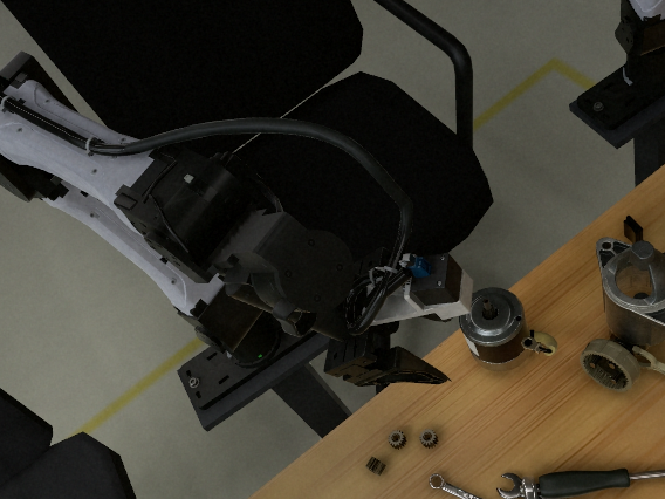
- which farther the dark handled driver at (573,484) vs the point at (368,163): The dark handled driver at (573,484).
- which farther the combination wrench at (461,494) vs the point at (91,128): The combination wrench at (461,494).
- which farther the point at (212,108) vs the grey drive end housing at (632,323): The point at (212,108).
